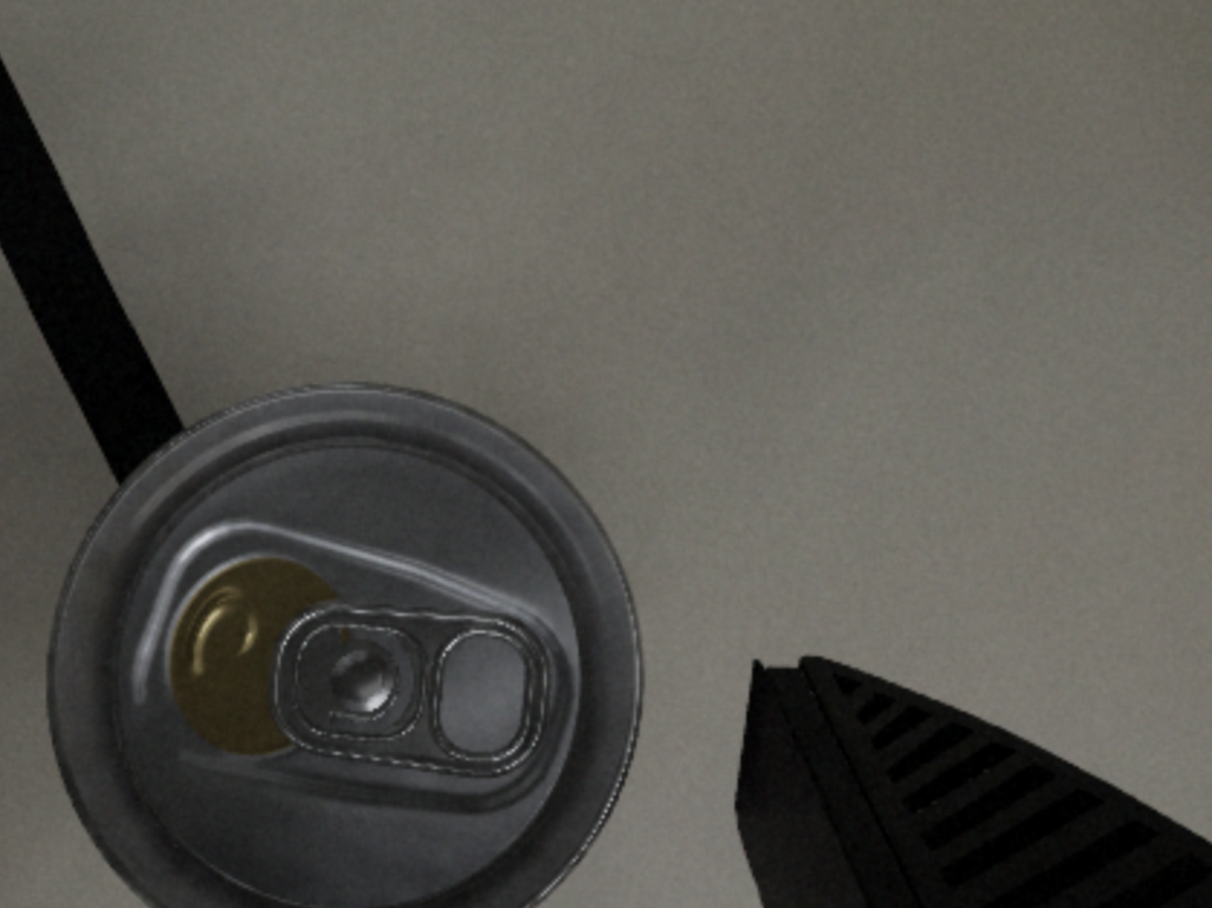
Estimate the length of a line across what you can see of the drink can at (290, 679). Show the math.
Real size ≈ 5.5 cm
Edge pixels: (46, 679), (645, 679)
Size in pixels = 645 - 46 = 599 px
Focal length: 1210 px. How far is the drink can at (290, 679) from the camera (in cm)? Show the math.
Depth = focal length · real size / size in pixels = 1210 · 5.5 / 599 = 11.1 cm
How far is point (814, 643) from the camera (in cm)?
26.6
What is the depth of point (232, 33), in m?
0.278
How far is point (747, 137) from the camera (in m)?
0.278
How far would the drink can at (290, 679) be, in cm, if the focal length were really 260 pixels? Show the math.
Depth = focal length · real size / size in pixels = 260 · 5.5 / 599 = 2.4 cm
